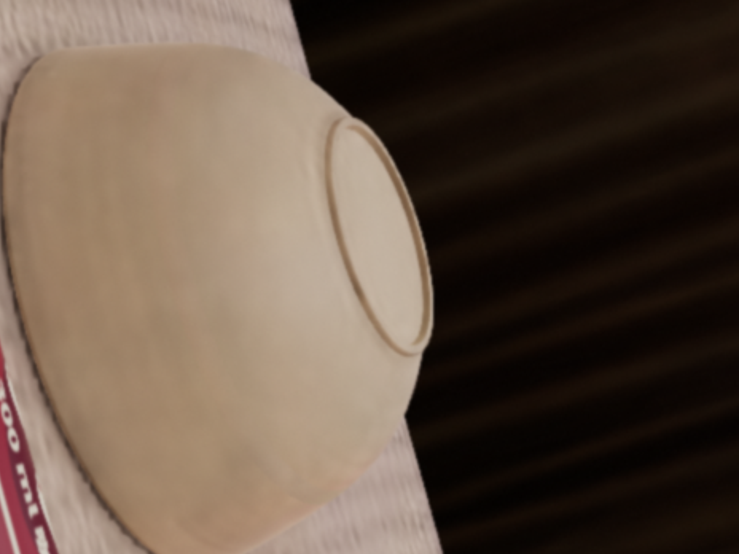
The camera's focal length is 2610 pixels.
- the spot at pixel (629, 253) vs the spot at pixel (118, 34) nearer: The spot at pixel (118, 34)
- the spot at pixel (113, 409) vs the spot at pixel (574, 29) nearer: The spot at pixel (113, 409)
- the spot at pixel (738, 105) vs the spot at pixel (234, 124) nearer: The spot at pixel (234, 124)
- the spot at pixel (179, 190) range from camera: 506 mm
